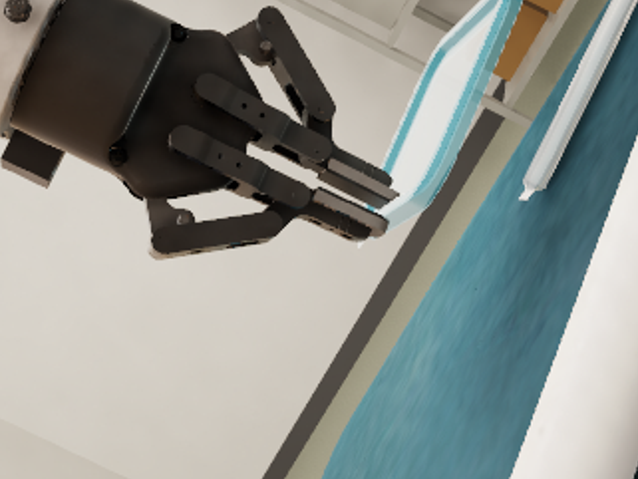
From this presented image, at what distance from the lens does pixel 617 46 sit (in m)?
0.780

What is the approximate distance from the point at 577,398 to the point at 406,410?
395 mm

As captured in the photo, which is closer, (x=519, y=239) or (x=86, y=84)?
(x=86, y=84)

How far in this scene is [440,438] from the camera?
75.0cm

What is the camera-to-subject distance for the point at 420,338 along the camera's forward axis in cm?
91.8

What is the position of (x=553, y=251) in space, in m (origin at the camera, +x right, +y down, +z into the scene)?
(0.116, 0.006, 0.708)

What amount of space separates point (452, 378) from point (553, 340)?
155 millimetres

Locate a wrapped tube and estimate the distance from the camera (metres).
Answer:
(579, 88), 0.773 metres

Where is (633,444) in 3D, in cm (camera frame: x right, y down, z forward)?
(10.2, 6.6, 46.7)

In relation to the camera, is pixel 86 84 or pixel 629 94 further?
pixel 629 94

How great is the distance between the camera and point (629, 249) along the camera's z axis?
0.487 m

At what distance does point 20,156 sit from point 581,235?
26.9 cm

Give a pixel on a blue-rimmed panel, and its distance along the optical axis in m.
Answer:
(438, 148), 0.597 m

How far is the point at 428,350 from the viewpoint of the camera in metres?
0.878

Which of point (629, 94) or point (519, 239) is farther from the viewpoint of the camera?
point (519, 239)

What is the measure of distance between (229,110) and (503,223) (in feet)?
0.838

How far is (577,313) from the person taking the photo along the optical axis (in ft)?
1.604

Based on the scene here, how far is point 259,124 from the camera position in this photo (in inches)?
25.33

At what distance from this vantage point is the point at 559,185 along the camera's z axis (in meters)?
0.758
